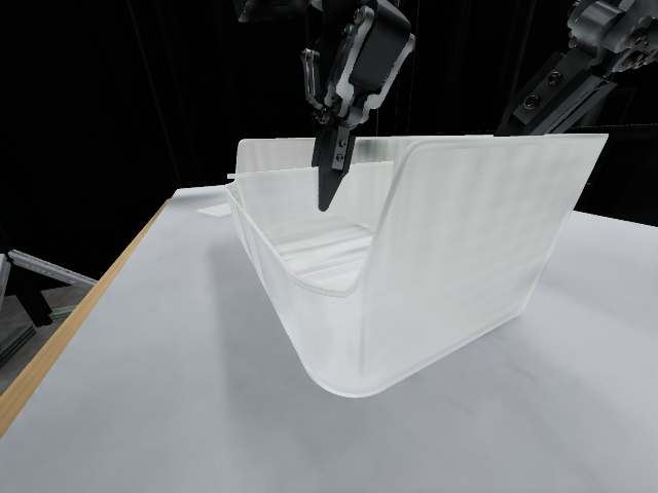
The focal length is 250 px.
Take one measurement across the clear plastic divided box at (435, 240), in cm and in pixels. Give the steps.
Real size ≈ 13.9 cm
Endpoints: (270, 299), (583, 188)
Apparent size = √((583 − 270)² + (299 − 188)²) = 332 px
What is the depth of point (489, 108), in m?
1.413
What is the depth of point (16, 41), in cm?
103.1
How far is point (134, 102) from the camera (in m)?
1.202
